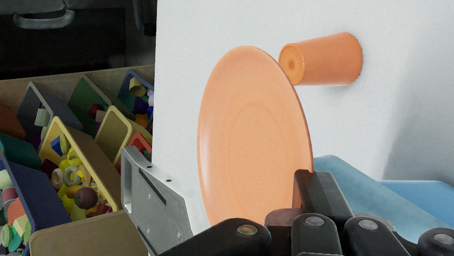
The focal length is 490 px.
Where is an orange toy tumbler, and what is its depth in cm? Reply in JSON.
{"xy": [328, 68], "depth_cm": 35.3}
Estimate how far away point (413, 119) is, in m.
0.341
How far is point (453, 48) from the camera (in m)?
0.305
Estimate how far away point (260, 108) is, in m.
0.203
